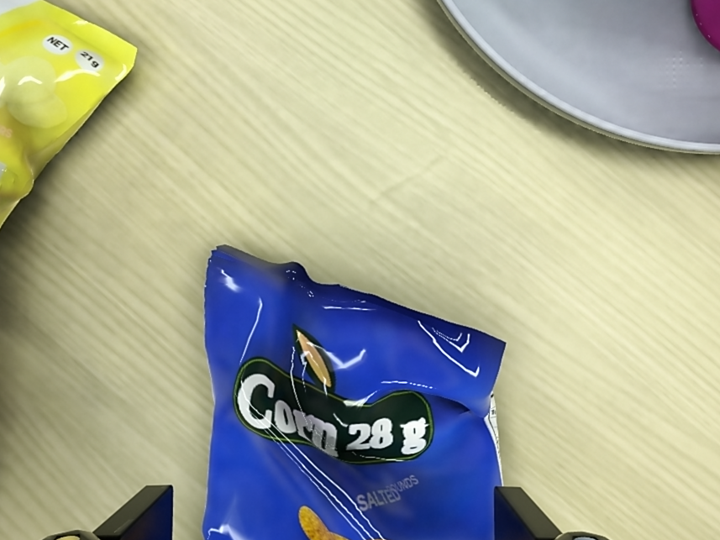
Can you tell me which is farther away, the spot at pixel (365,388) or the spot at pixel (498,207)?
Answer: The spot at pixel (498,207).
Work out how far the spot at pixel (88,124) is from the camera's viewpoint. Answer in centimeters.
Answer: 25.0 centimetres.
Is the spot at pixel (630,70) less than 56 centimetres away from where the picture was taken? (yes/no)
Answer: Yes.
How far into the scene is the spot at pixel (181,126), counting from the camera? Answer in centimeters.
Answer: 25.0 centimetres.
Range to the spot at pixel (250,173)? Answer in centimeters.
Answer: 24.9 centimetres.
